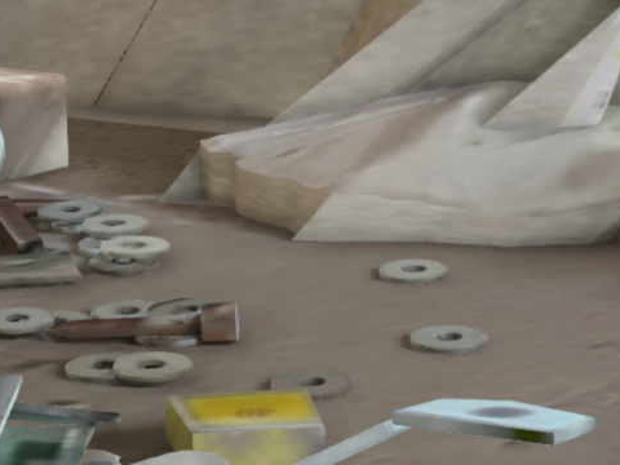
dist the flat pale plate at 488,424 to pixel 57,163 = 64.7 centimetres
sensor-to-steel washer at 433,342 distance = 90.7 centimetres
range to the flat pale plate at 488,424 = 52.9 centimetres
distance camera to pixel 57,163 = 115.6 centimetres
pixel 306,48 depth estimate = 123.4 centimetres
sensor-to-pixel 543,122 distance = 105.7 centimetres
